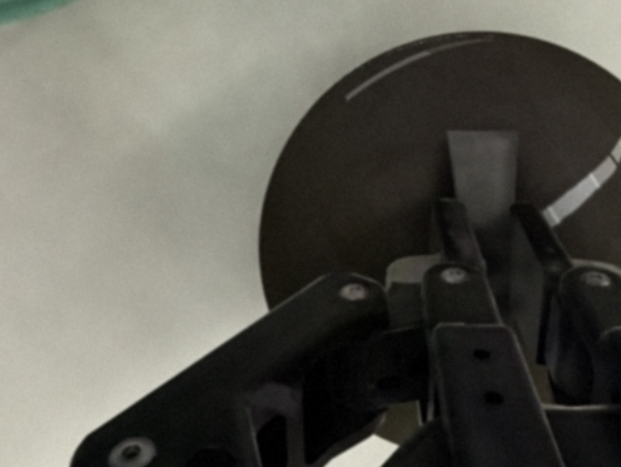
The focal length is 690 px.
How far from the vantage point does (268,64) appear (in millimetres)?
256

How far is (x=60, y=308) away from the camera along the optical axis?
28.8cm

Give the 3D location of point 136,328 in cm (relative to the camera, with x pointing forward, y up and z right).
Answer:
(28.7, -3.7, -6.9)

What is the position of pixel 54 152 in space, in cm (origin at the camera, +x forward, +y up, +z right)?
(27.3, 3.3, -10.0)

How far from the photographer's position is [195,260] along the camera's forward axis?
0.277 m

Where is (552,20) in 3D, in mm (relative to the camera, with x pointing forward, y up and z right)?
(241, 78, 89)

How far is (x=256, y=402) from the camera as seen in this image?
98mm

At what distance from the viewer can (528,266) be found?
0.468 feet

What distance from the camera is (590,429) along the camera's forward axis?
0.305 ft

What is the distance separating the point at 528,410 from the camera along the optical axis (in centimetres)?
8.6

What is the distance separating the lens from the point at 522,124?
16.4 centimetres

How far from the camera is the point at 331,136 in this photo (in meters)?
0.172
